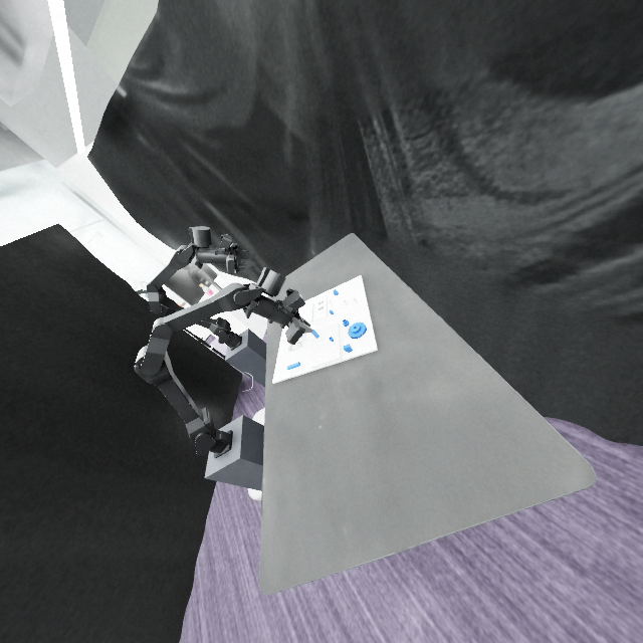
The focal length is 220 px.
**Report the depth value at the surface at (481, 470). (Unit: cm)**
36.4 cm

**The surface at (499, 417) or the surface at (385, 318): which one is nearer the camera?**
the surface at (499, 417)

**Based on this photo, what's the distance between the surface at (481, 470) and the surface at (426, 453), in cm?**
8.5 cm

**Let me know the depth of the surface at (426, 453). (Unit: cm)**
41.7 cm

**I want to know how far the surface at (476, 373) is from the camera. (Unit: cm)**
46.0 cm

**Give me the depth of the surface at (267, 498). (Unit: cm)**
52.2 cm

